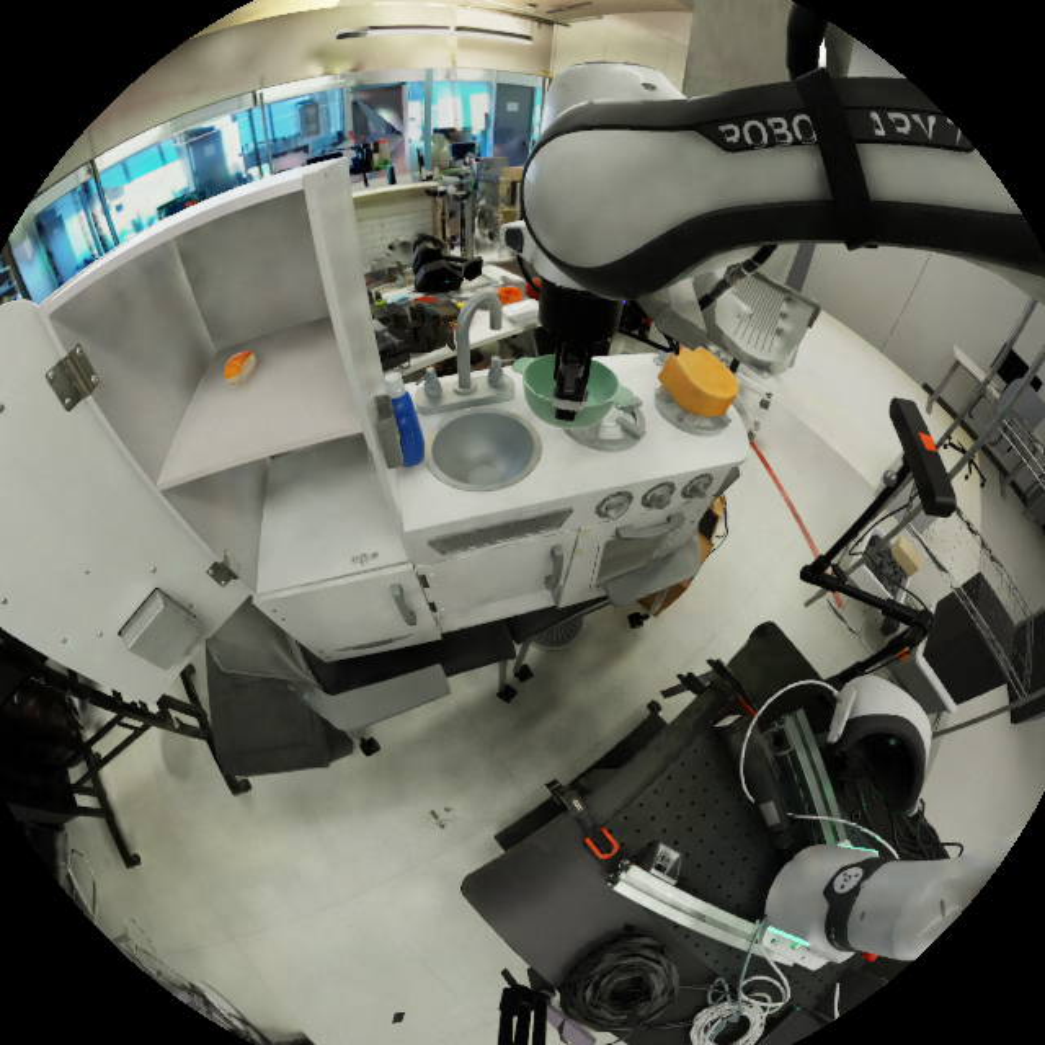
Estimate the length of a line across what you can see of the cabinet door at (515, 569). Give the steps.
Actual span ≈ 24.1 cm
Edge pixels: (424, 591), (571, 557)
Apparent span = √((571 − 424)² + (591 − 557)²) = 151 px
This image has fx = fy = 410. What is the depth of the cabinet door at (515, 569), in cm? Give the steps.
Depth = focal length × actual span / apparent span = 410 × 24.1 / 151 = 65.4 cm
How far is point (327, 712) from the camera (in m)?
0.541
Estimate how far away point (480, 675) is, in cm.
120.8
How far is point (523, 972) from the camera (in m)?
0.649
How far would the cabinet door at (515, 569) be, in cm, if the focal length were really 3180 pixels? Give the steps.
Depth = focal length × actual span / apparent span = 3180 × 24.1 / 151 = 507.5 cm
